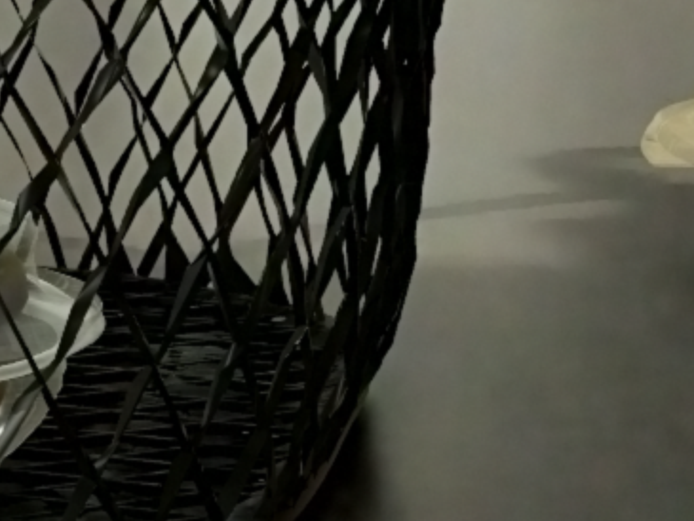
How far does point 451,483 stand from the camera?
435 millimetres

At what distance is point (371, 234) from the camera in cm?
41.1

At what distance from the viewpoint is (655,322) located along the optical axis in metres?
0.508

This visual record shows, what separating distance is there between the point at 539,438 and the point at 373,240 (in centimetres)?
5.0

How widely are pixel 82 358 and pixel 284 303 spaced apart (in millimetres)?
33

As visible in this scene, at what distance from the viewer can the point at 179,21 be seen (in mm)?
748

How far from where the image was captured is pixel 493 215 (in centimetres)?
57.3

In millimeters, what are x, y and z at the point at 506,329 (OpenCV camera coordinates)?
(18, 8, 505)

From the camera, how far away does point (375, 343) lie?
0.426m

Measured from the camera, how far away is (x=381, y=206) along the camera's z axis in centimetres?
41.1

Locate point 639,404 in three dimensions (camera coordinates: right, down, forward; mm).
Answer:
(31, 15, 468)

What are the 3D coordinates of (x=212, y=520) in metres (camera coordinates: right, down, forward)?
(-0.012, 0.023, 0.396)

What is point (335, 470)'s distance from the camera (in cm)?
44.1

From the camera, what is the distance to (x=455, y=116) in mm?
649
